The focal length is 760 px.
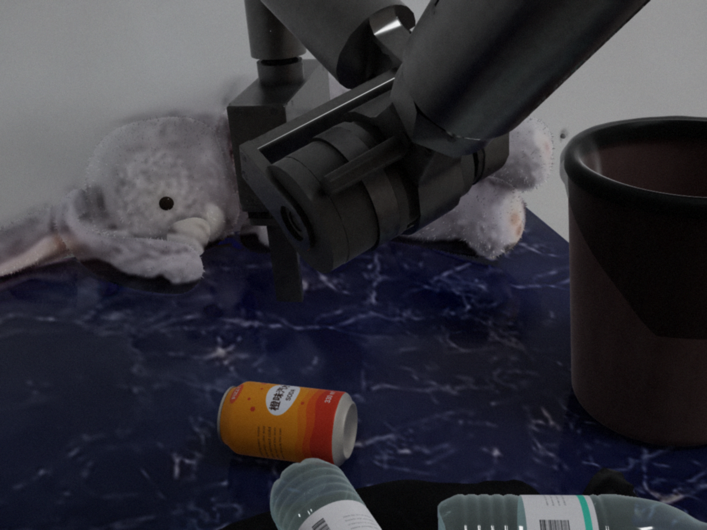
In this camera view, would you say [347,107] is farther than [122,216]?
No

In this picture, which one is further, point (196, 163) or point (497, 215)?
point (196, 163)

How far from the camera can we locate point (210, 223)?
1017 millimetres

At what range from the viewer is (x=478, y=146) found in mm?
330

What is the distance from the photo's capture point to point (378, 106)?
0.386 metres

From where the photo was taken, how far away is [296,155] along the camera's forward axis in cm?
37.3

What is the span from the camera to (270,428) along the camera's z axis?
0.650 metres

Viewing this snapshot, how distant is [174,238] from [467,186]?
661 mm

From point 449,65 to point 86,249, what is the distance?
0.799 metres

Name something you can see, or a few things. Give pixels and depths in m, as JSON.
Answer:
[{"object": "grey plush bunny", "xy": [159, 228], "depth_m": 0.989}, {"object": "orange soda can", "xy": [258, 409], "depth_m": 0.657}]

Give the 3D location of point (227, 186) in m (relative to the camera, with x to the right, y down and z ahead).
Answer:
(-0.170, -0.106, 1.021)

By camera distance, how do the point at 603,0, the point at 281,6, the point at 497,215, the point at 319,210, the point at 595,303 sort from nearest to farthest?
the point at 603,0 < the point at 319,210 < the point at 281,6 < the point at 595,303 < the point at 497,215

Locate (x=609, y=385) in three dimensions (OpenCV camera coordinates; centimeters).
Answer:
(22.5, 10.6, 66.4)

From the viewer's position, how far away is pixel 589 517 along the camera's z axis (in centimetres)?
50.9

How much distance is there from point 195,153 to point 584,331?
0.563 metres

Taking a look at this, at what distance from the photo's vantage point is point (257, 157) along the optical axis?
1.268 ft

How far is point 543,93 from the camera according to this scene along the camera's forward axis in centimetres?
27.7

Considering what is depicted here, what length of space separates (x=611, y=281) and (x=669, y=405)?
0.124 m
